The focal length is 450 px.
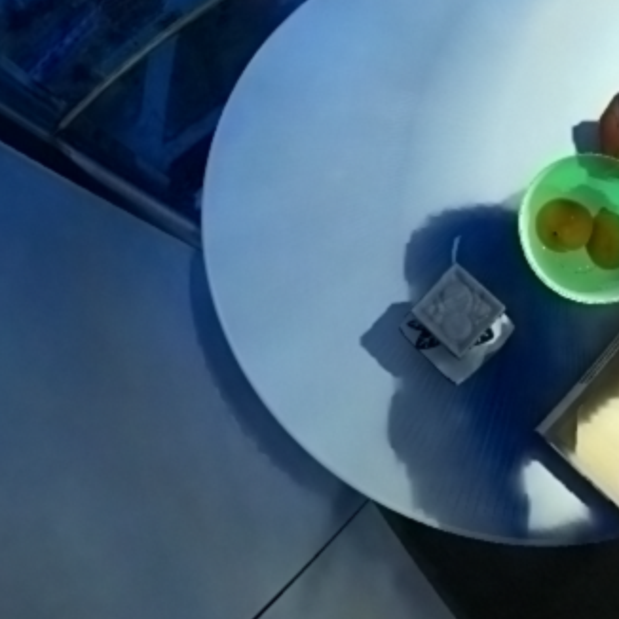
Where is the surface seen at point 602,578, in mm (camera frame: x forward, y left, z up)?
(1145, -964, -964)

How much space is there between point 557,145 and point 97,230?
3.084ft

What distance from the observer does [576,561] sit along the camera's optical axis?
1.19 meters

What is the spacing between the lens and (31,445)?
20.09 inches

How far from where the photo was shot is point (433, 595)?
4.294ft

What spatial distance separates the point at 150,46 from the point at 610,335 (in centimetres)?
114.5

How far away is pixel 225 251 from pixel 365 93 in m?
0.27

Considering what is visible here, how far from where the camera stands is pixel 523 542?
393mm

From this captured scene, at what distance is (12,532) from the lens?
40.4cm

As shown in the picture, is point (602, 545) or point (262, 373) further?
point (602, 545)

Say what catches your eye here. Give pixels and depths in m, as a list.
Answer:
- grey block [449,321]: 0.335 m

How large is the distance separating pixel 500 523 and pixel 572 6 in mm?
689

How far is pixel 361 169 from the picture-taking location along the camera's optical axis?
1.711 feet

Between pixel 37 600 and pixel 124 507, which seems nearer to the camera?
pixel 37 600

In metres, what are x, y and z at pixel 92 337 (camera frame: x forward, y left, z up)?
(0.764, 0.397, -0.048)

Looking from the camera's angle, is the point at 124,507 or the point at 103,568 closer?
the point at 103,568

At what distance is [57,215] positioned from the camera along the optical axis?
84.9 cm

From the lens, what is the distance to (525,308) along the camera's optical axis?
1.421 ft
